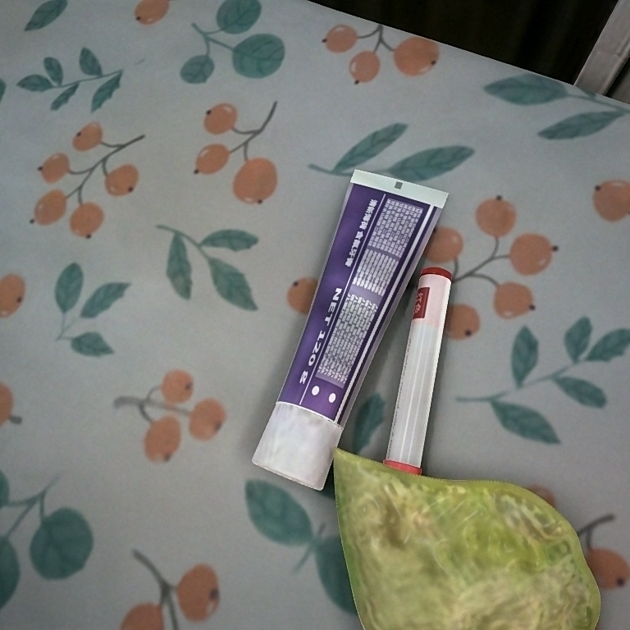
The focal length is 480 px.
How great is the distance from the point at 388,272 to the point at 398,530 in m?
0.115

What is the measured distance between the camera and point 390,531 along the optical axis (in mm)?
182

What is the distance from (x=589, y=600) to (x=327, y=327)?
146 millimetres

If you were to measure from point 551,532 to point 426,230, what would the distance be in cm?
14.8

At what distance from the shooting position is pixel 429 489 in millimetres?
186

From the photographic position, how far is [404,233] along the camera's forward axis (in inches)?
9.69

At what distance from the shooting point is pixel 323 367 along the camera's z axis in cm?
21.2

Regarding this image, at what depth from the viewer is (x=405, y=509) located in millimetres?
183

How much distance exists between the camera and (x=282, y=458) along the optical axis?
19.6 centimetres

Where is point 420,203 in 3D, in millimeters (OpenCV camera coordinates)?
(57, -60, 260)

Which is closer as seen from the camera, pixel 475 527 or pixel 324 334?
pixel 475 527

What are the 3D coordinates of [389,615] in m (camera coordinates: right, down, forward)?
(0.028, 0.113, 0.181)

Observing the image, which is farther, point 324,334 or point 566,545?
point 324,334

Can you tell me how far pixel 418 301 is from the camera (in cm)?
23.4

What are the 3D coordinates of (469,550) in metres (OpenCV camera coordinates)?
(0.056, 0.086, 0.176)

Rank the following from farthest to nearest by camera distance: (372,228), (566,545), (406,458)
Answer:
(372,228)
(406,458)
(566,545)

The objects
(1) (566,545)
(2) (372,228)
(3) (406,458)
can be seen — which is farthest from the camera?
(2) (372,228)

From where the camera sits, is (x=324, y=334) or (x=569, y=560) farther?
(x=324, y=334)

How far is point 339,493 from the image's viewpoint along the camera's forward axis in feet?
0.650

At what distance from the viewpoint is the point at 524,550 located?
0.173 meters

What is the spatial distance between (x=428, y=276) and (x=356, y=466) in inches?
3.82

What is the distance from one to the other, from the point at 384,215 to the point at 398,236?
0.051 ft

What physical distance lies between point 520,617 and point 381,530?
58 mm
